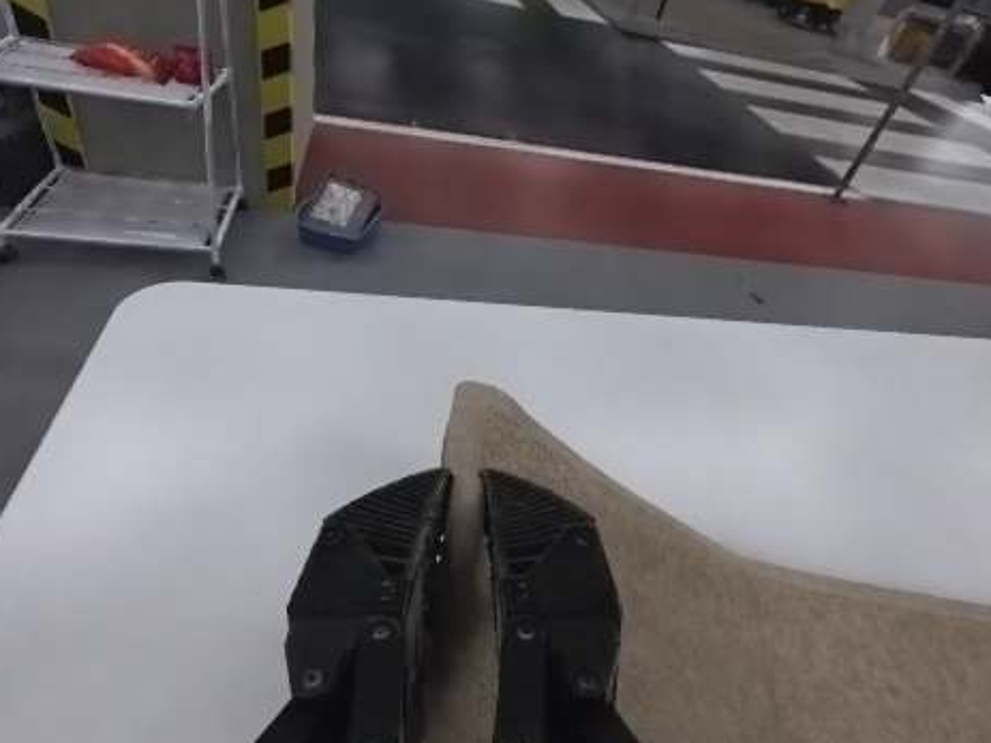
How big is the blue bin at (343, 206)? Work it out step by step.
Actual size ≈ 25.8 cm
Opposite edges: (302, 201), (377, 233)
Size in pixels = √((377 - 302)² + (233 - 201)²) = 82 px
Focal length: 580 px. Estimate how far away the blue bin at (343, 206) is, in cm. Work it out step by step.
Depth = focal length · actual size / size in pixels = 580 · 25.8 / 82 = 182.5 cm
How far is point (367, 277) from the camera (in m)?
1.811
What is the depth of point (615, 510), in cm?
26.7
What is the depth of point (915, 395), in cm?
49.0
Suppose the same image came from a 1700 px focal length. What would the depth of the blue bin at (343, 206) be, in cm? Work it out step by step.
Depth = focal length · actual size / size in pixels = 1700 · 25.8 / 82 = 534.9 cm
